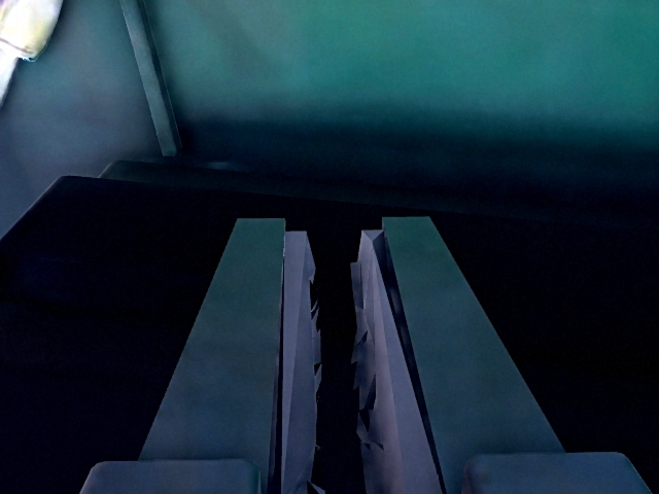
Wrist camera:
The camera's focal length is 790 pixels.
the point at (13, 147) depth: 25.4 cm
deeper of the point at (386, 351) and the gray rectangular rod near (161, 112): The gray rectangular rod near (161, 112)
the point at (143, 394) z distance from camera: 12.8 cm
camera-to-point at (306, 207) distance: 19.6 cm
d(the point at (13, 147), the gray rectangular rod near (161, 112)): 5.6 cm
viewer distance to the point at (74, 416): 12.4 cm
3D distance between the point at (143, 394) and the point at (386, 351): 8.5 cm
